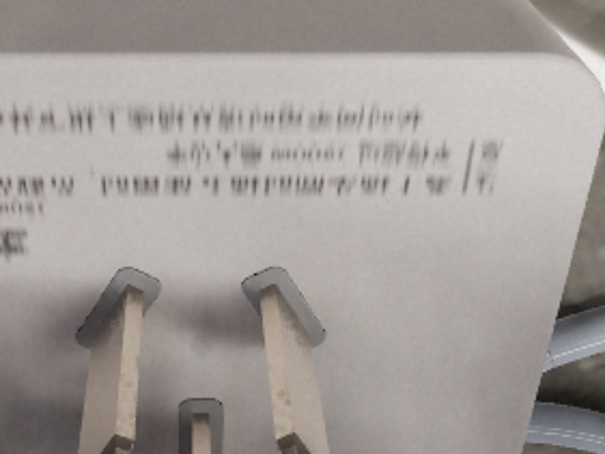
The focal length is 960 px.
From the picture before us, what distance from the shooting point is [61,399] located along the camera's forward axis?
0.082 m

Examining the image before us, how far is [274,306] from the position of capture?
0.246ft

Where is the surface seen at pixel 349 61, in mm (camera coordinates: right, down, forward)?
(3, -12, 68)

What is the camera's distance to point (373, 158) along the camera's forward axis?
0.237ft

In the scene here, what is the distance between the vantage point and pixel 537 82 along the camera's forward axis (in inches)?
2.76

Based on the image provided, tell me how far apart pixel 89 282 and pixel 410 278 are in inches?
1.02

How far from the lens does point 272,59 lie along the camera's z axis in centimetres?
6.7

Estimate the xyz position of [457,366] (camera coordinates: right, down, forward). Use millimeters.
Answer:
(13, 12, 84)

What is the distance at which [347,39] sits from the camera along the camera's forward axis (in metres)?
0.070

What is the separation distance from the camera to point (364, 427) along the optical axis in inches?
3.44

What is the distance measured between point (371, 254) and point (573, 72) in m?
0.020

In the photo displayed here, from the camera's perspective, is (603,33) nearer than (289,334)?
No

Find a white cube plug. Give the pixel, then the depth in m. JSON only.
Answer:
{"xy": [132, 162], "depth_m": 0.070}

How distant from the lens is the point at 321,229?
0.075 meters

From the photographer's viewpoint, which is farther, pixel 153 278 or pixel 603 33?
pixel 603 33

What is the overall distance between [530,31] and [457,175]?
1.2 cm
